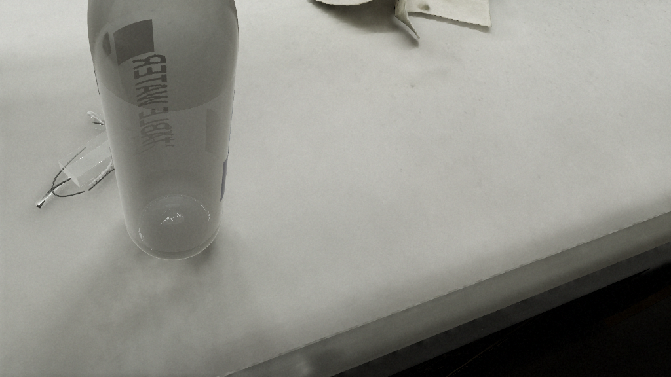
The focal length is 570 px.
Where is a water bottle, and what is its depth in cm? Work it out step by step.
Pixel: (162, 187)
Edge pixels: (106, 130), (230, 130)
Size in pixels = 230 - 106 = 124 px
True size ~ 6.8 cm
Distance = focal length * true size / size in pixels = 570 * 6.8 / 124 = 31.3 cm
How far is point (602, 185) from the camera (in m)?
0.581
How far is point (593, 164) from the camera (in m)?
0.594
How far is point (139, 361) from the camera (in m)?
0.404
